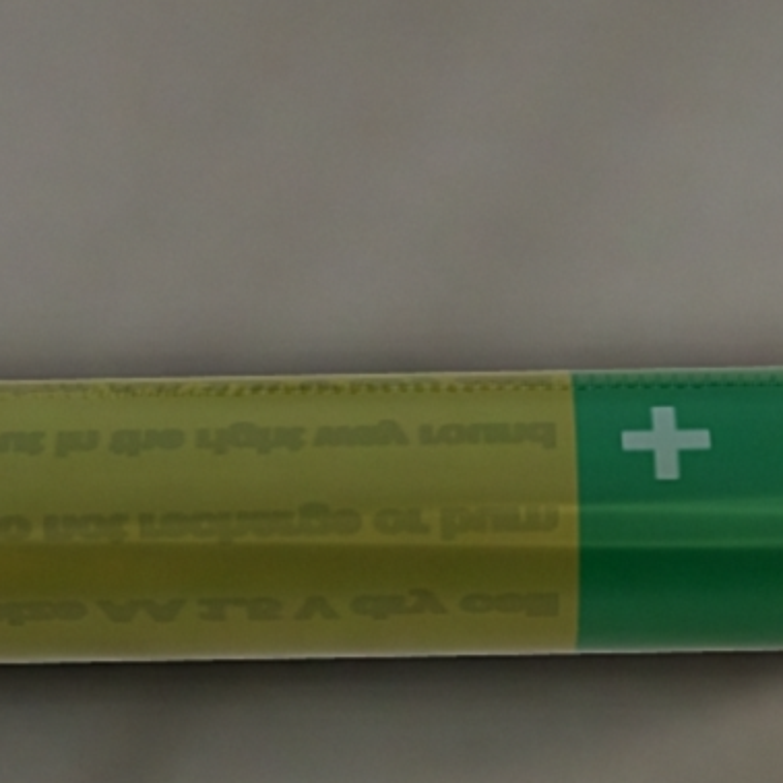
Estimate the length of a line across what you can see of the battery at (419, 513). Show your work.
Real size ≈ 1.3 cm
Endpoints: (417, 374), (422, 654)
Size in the image = √((422 − 417)² + (654 − 374)²) = 280 px
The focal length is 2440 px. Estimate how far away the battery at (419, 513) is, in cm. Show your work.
Distance from the camera = focal length × real size ÷ size in the image = 2440 × 1.3 ÷ 280 = 11.3 cm
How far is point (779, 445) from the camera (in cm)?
11.1
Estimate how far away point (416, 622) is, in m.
0.113
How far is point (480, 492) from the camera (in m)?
0.111
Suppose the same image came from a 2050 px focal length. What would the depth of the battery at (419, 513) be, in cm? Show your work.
Distance from the camera = focal length × real size ÷ size in the image = 2050 × 1.3 ÷ 280 = 9.5 cm
